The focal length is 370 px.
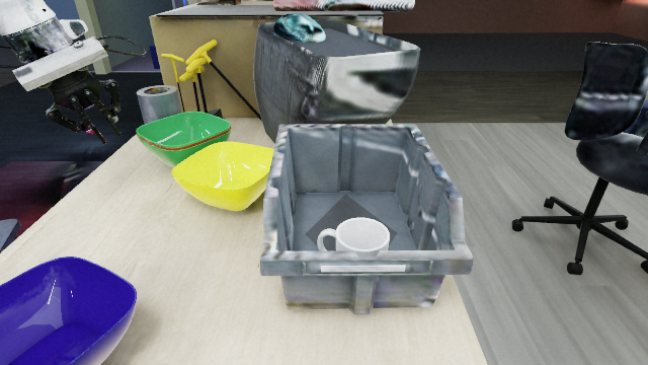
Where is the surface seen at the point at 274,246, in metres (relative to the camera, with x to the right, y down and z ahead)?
(-0.067, 0.087, 0.509)

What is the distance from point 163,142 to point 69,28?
381mm

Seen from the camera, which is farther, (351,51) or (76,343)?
(351,51)

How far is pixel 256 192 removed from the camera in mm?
769

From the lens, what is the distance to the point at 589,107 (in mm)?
1654

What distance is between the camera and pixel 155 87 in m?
1.060

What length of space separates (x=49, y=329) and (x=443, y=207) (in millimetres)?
592

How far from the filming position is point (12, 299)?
0.511m

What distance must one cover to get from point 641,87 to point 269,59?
4.996 feet

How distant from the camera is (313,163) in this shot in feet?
2.591

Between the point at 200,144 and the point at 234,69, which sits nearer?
the point at 200,144

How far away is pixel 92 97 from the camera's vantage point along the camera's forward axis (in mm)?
703

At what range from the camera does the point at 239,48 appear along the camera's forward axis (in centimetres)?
116.8

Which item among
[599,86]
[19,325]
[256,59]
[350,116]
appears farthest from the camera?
[599,86]

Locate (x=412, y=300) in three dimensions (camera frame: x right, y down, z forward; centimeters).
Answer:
(13.3, 17.7, 56.3)

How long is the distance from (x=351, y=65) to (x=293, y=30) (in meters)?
0.281

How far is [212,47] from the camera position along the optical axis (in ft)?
3.750

